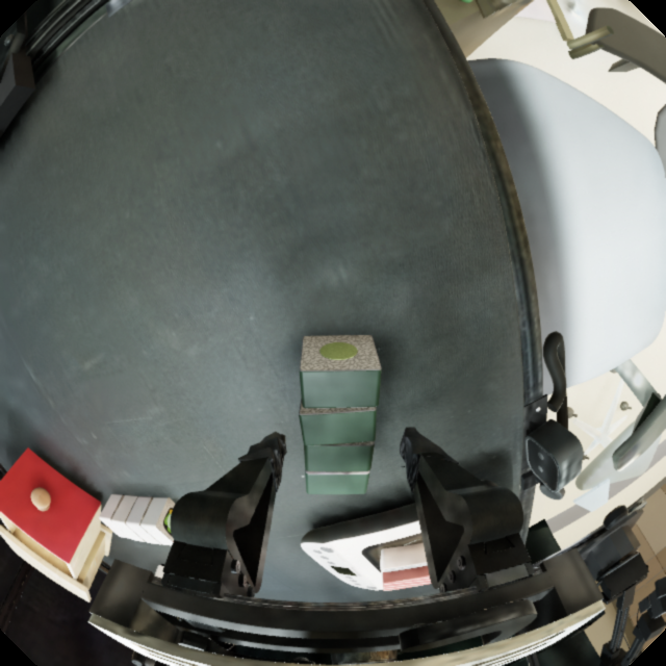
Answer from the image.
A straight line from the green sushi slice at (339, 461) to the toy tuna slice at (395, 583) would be 14.2 centimeters long.
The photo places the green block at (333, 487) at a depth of 16.5 centimeters.
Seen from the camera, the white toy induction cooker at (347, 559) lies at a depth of 21.9 centimeters.
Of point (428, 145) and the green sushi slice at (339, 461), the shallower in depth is point (428, 145).
